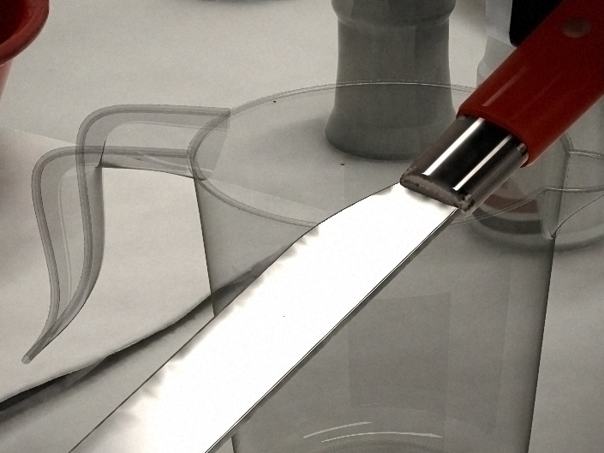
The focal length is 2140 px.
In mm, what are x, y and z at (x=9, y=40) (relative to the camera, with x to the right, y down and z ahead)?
(-82, -52, 598)

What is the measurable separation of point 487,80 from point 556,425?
0.217 meters

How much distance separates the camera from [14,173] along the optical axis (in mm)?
655

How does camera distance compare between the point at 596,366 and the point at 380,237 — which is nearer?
the point at 380,237

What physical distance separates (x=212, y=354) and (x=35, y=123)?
42.5 centimetres

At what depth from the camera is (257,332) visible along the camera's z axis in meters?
0.289

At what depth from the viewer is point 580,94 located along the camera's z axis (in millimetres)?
312

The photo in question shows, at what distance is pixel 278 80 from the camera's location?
736mm

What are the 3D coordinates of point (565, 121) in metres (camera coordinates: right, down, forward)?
(0.038, -0.015, 0.311)

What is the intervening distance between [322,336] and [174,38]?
0.499m

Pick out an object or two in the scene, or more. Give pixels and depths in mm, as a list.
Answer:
- red handled knife (382,231): 300 mm

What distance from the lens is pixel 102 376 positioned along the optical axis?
1.785 feet

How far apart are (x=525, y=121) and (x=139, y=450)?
0.075 m

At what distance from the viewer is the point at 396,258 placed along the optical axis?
0.968 ft

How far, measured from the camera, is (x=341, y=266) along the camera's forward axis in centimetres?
29.6

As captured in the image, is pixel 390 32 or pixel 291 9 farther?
pixel 291 9

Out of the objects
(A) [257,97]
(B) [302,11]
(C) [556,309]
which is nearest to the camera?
(C) [556,309]

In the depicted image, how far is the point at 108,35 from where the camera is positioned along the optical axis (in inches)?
30.72
